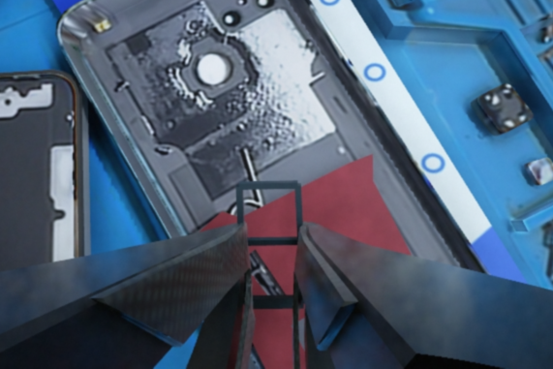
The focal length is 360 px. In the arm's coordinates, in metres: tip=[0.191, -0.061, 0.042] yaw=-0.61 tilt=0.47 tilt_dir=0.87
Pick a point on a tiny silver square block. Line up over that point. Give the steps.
Tiny silver square block: at (542, 168)
Going straight down, the gripper lands at: (273, 244)
Offset right in the picture ≈ 0.092 m
Offset up in the picture ≈ 0.025 m
Picture right, in the arm's axes = (cos(yaw), sin(yaw)) = (cos(-0.61), sin(-0.61)) = (0.820, -0.573)
Picture up, in the arm's axes = (-sin(yaw), cos(yaw)) = (0.573, 0.820)
Move = offset right × picture right + offset up × picture up = 0.092 × (0.820, -0.573) + 0.025 × (0.573, 0.820) = (0.090, -0.032) m
New position = tip + move = (0.191, -0.061) + (0.090, -0.032) = (0.281, -0.093) m
Length of the move = √(0.090² + (-0.032)²) = 0.096 m
Lined up to begin with (within 0.02 m)? 0.096 ≥ 0.02, so no
